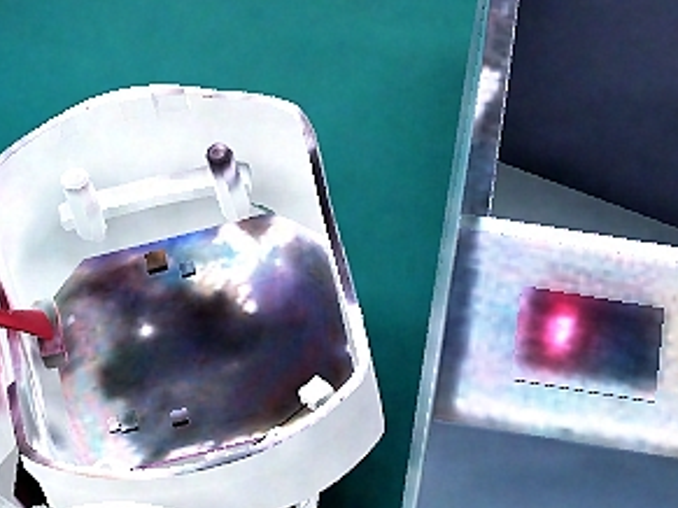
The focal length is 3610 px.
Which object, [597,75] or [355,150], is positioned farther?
[355,150]

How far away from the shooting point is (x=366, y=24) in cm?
78.7

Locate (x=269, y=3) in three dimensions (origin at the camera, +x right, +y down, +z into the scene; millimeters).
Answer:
(-15, -55, 788)

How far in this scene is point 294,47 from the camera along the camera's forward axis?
2.567 feet

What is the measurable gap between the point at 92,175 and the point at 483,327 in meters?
0.151

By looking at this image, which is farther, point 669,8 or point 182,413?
point 182,413

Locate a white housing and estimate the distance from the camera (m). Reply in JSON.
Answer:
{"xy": [215, 334], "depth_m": 0.689}

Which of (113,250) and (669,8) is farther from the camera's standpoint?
(113,250)

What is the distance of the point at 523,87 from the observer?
0.649 m

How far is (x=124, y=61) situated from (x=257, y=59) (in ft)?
0.094

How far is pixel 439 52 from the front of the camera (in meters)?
0.785

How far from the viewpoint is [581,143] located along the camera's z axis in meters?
0.661

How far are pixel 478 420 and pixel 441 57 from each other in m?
0.236

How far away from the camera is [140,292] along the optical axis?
0.696 meters

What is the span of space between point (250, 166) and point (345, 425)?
0.066 meters

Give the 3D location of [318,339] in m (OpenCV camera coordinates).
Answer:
(-0.004, 0.016, 0.684)

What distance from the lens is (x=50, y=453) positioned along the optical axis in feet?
2.243

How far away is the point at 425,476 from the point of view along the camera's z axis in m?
0.573
